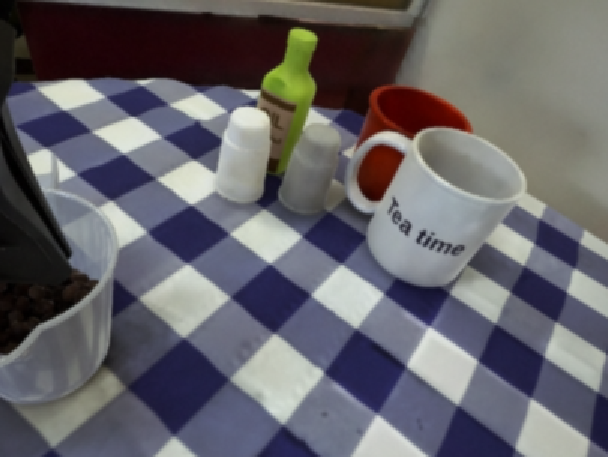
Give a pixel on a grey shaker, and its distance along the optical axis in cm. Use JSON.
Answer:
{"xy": [299, 178], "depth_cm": 34.2}

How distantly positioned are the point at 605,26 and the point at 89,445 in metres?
0.726

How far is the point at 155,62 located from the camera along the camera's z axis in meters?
0.703

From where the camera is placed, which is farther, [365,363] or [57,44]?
[57,44]

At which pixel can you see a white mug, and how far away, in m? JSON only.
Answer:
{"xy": [421, 208], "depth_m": 0.295}

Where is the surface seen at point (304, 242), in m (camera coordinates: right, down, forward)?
(-0.001, 0.012, 0.342)

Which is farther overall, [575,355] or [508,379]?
[575,355]

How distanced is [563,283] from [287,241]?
0.254 metres

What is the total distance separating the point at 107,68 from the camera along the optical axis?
2.225 feet

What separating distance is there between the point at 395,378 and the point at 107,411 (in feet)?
0.578

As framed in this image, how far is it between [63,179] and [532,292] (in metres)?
0.398

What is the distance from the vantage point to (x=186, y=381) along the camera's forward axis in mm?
240

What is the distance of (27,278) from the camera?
0.556ft

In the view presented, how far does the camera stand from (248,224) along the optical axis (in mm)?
341

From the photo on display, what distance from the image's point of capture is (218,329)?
268mm

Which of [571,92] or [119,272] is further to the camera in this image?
[571,92]

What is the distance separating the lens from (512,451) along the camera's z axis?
0.262 meters

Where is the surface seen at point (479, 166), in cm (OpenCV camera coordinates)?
(13.6, -4.8, 33.9)

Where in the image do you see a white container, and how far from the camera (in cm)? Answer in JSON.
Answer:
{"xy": [248, 128], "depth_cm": 31.2}

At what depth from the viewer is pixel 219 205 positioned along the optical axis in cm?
34.8
